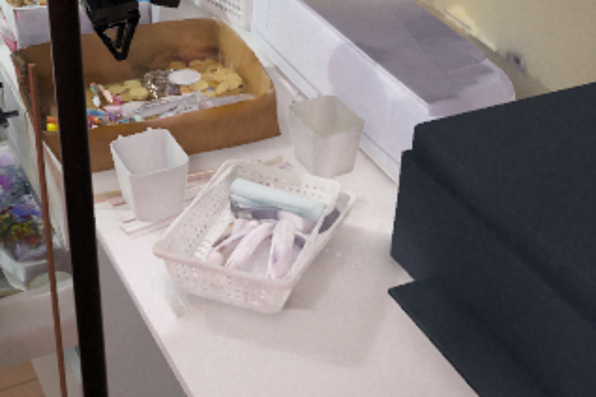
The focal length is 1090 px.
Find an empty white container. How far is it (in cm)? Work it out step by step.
Position in the image: (163, 184)
Edge pixels: (143, 133), (166, 217)
Apparent size = sqrt((166 - 143)^2 + (217 - 133)^2) = 87 px
Real size: about 11.6 cm
Distance from the camera = focal length * real size / apparent size = 1090 * 11.6 / 87 = 145.3 cm
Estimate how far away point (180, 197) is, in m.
1.372
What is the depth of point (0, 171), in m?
1.954
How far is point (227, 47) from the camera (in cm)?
172.1
